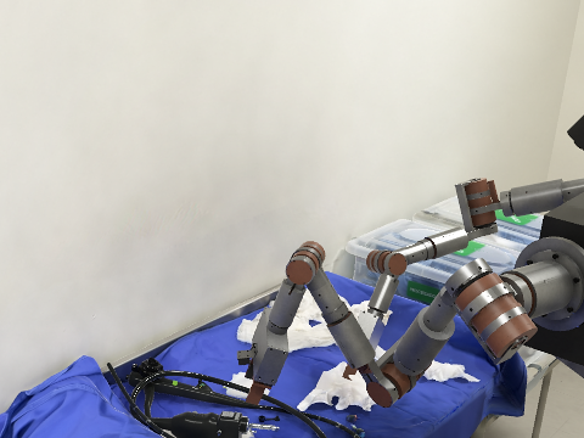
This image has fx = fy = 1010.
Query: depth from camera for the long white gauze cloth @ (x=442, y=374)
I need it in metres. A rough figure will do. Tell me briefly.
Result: Maybe 2.5 metres.
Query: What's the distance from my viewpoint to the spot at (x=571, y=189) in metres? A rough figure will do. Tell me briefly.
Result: Its depth is about 2.5 metres.
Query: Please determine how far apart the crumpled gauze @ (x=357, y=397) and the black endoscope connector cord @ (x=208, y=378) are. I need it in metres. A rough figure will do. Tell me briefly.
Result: Best guess: 0.3 metres.
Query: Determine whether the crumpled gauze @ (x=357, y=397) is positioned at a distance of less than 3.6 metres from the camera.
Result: yes
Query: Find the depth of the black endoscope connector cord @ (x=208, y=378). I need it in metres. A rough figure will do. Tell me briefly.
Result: The black endoscope connector cord @ (x=208, y=378) sits about 2.3 metres away.
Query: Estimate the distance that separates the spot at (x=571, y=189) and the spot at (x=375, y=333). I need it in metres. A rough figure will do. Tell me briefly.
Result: 0.6 metres
